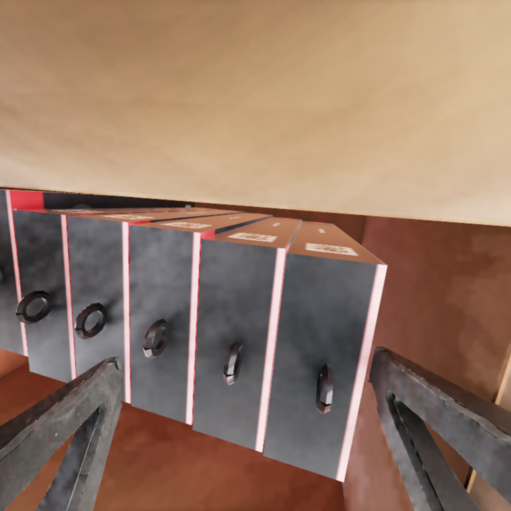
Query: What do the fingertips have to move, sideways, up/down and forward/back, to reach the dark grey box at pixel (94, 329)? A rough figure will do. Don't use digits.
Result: two inches left, zero inches up, zero inches forward
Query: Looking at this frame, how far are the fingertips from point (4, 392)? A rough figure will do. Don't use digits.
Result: twelve inches
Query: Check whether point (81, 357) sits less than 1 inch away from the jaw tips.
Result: no
